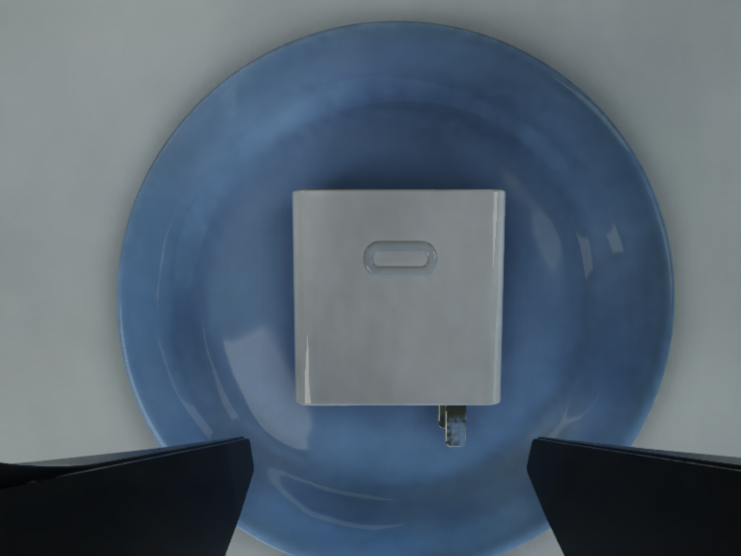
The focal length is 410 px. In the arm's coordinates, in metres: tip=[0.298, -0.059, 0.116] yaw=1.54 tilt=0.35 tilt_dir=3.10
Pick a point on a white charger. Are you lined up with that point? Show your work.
White charger: at (379, 279)
Spot straight below the gripper: (385, 404)
Error right in the picture ~ -0.003 m
Error up in the picture ~ 0.046 m
Picture right, in the arm's axes = (cos(yaw), sin(yaw)) = (cos(1.54), sin(1.54)) = (0.031, 1.000)
Picture up, in the arm's axes = (-sin(yaw), cos(yaw)) = (-1.000, 0.031)
Move = error right * picture right + error up * picture up = -0.003 * (0.031, 1.000) + 0.046 * (-1.000, 0.031) = (-0.046, -0.002) m
Goal = tip + move = (0.298, -0.059) + (-0.046, -0.002) = (0.252, -0.061) m
Length of the move = sqrt((-0.046)**2 + (-0.002)**2) = 0.046 m
Lined up (within 0.02 m)? 0.046 >= 0.02, so no
